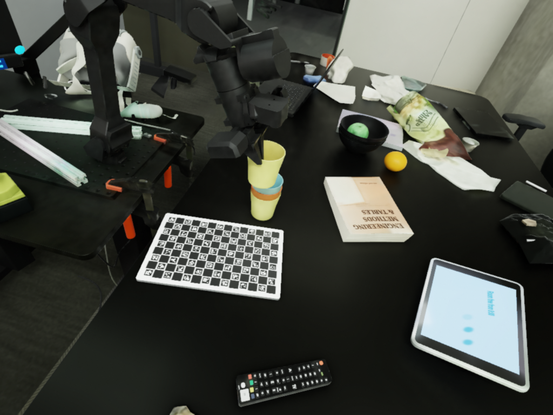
quick q: the white napkin at pixel (470, 176) under 200cm from the cam? Reply YES or NO.
YES
Who's farther from the camera here, point (48, 253) or the black remote at pixel (263, 385)? Use a full sentence.
Of point (48, 253) and the black remote at pixel (263, 385), the one sitting further away is point (48, 253).
Give me the depth of the yellow cup at pixel (277, 153). I need it in centimeters. Tell me briefly.
The depth of the yellow cup at pixel (277, 153) is 66.8cm.
Depth to the green snack bag at pixel (412, 120), please. I need it in centimeters. Use a full sentence.
The green snack bag at pixel (412, 120) is at a depth of 133.5cm.
Quick one: point (324, 96) nearer the lens than the white tablet at pixel (479, 339)? Reply YES or NO.
NO
